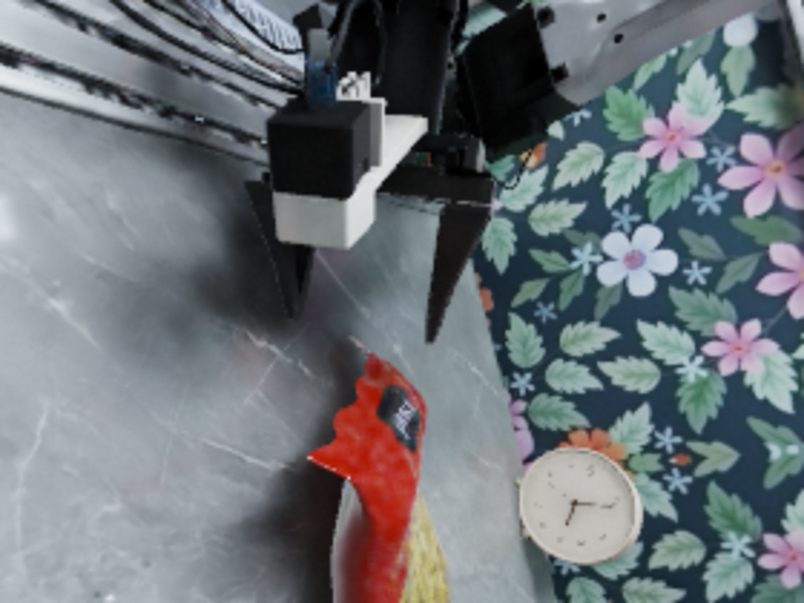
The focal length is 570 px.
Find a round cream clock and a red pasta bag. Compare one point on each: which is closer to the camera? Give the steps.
Round cream clock: at (564, 483), depth ≈ 63.7 cm
Red pasta bag: at (389, 423), depth ≈ 28.8 cm
Depths: 28.8 < 63.7
Closer to the camera: red pasta bag
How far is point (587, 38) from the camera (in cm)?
37.7
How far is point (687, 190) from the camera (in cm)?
68.3
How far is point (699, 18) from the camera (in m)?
0.348
